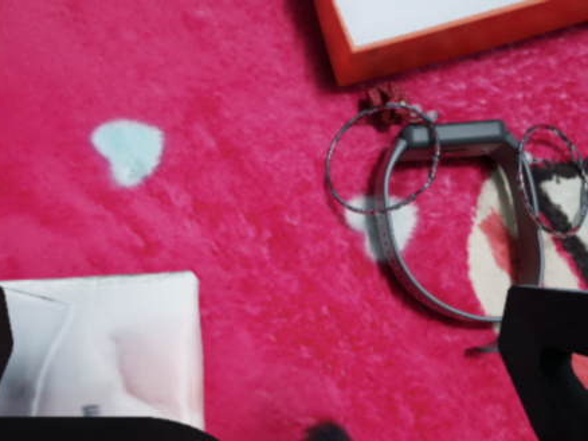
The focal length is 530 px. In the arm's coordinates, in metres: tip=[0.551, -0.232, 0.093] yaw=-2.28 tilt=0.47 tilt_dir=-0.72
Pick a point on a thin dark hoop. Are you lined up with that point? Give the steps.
Thin dark hoop: at (551, 231)
Where the gripper would land: (248, 311)
Gap right in the picture ≈ 0.124 m
Gap up in the picture ≈ 0.032 m
Picture right, in the arm's axes = (cos(yaw), sin(yaw)) = (cos(-2.28), sin(-2.28)) = (-0.651, -0.759)
Picture up, in the arm's axes = (-sin(yaw), cos(yaw)) = (0.759, -0.651)
Move = gap right × picture right + gap up × picture up = 0.124 × (-0.651, -0.759) + 0.032 × (0.759, -0.651) = (-0.056, -0.115) m
Target = tip + move = (0.551, -0.232) + (-0.056, -0.115) = (0.495, -0.347) m
Distance to move = √((-0.056)² + (-0.115)²) = 0.128 m
Lined up (within 0.02 m)? 0.128 ≥ 0.02, so no
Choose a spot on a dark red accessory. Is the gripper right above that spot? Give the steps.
Dark red accessory: at (396, 93)
Where the gripper would land: (248, 311)
Gap right in the picture ≈ 0.065 m
Gap up in the picture ≈ 0.095 m
Picture right, in the arm's axes = (cos(yaw), sin(yaw)) = (cos(-2.28), sin(-2.28)) = (-0.651, -0.759)
Picture up, in the arm's axes = (-sin(yaw), cos(yaw)) = (0.759, -0.651)
Move = gap right × picture right + gap up × picture up = 0.065 × (-0.651, -0.759) + 0.095 × (0.759, -0.651) = (0.030, -0.111) m
Target = tip + move = (0.551, -0.232) + (0.030, -0.111) = (0.581, -0.343) m
Distance to move = √(0.030² + (-0.111)²) = 0.115 m
Lined up (within 0.02 m)? 0.115 ≥ 0.02, so no
